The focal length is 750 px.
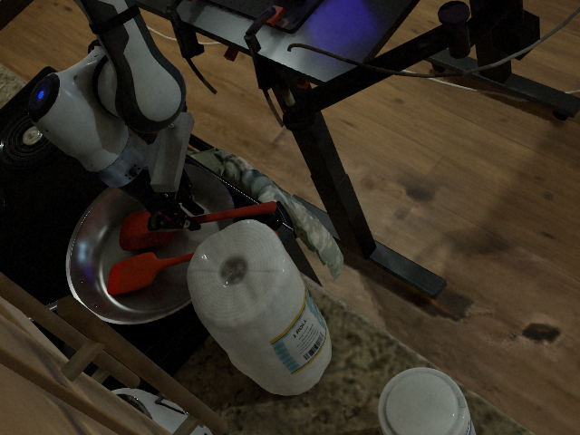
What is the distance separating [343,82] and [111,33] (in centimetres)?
30.3

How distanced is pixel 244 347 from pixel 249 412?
227 millimetres

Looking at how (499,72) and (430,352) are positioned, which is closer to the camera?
(430,352)

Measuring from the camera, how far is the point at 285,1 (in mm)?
1374

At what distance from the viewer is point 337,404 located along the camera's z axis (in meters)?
1.15

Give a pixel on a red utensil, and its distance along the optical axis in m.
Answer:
[131,270], 1.285 m

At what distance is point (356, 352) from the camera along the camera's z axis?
46.65 inches

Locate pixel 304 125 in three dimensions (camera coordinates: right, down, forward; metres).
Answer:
(0.019, -0.123, 1.004)

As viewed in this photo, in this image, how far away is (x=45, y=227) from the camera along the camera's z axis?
1.44 m

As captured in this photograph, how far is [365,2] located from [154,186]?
52.6 centimetres

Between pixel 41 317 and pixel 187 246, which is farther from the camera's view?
pixel 187 246

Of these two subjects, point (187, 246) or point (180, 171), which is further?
point (187, 246)

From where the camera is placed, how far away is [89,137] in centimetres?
104.6

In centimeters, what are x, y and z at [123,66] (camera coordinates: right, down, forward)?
(-21.4, -19.4, 96.8)

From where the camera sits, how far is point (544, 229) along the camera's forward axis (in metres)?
2.13

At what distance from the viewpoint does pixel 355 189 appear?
238.9cm

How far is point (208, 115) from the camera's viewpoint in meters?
2.75

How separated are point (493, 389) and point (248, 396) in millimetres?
962
